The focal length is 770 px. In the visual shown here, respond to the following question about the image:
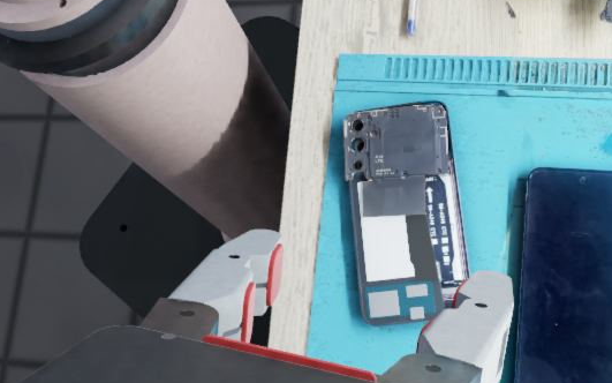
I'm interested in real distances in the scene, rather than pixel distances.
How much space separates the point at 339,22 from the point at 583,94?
7.48 inches

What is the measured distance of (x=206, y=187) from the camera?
746 millimetres

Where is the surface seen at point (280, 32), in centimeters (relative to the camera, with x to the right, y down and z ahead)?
(-3.9, -24.3, 119.6)

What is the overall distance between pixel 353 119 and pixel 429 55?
78 mm

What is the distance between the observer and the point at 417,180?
1.781 feet

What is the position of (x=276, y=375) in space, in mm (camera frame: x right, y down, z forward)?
(-10, 63, 265)

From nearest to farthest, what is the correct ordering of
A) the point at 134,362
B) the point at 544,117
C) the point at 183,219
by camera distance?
1. the point at 134,362
2. the point at 544,117
3. the point at 183,219

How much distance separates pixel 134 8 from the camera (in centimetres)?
48.5

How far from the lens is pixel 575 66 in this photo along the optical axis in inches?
21.87

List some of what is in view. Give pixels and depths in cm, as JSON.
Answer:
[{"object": "black phone", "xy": [563, 376], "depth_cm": 48.4}, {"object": "open phone", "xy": [414, 280], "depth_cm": 52.6}]

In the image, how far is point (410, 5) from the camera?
59.1 centimetres

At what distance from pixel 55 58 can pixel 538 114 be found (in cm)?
32.9

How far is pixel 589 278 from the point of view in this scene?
497 millimetres

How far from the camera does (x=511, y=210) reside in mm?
534

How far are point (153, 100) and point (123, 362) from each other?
33.5cm

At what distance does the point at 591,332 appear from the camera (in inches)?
19.19

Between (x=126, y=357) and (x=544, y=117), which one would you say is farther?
(x=544, y=117)
